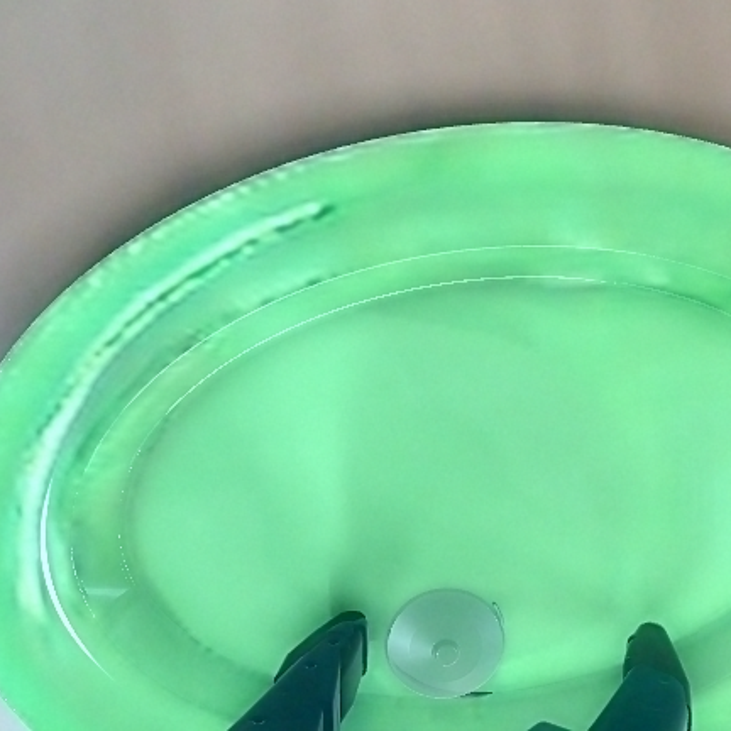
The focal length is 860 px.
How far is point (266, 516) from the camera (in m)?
0.188
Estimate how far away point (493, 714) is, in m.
0.198
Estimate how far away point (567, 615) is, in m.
0.197
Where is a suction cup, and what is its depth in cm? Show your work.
Position in the image: (450, 652)
Edges: (384, 643), (503, 643)
Size in the image = 503 − 384 = 119 px
Physical size ≈ 2.7 cm
Distance from the camera = focal length × physical size / size in the image = 860 × 2.7 / 119 = 19.5 cm
